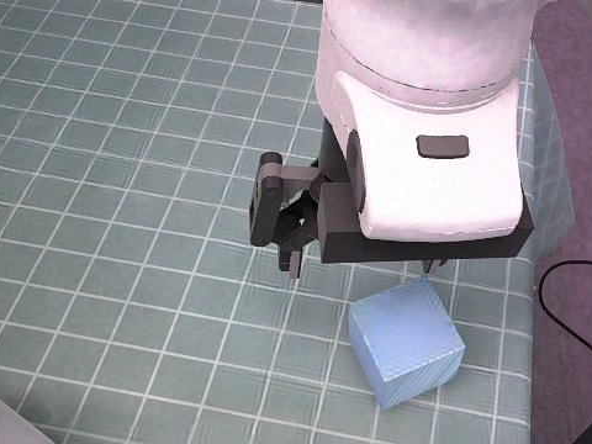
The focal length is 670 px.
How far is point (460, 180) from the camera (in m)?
0.260
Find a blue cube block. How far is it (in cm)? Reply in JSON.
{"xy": [407, 360], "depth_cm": 50.5}
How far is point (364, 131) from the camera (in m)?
0.259
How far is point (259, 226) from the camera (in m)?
0.375
